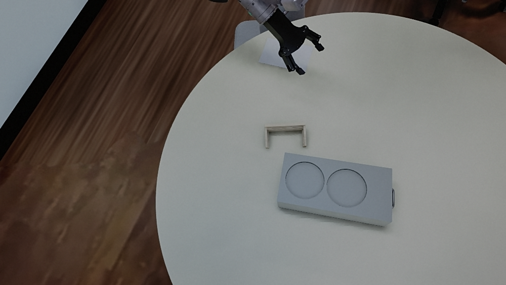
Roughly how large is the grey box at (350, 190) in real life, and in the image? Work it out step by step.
Real size ≈ 25.4 cm
Edge pixels: (280, 179), (394, 198)
Apparent size = √((394 - 280)² + (198 - 179)²) = 116 px
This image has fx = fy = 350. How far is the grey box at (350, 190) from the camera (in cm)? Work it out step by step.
Depth = focal length · real size / apparent size = 350 · 25.4 / 116 = 76.6 cm
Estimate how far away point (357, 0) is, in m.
2.008
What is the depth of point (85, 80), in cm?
201.2
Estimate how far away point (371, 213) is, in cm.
76.1
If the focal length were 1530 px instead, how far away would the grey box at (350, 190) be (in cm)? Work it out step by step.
Depth = focal length · real size / apparent size = 1530 · 25.4 / 116 = 335.0 cm
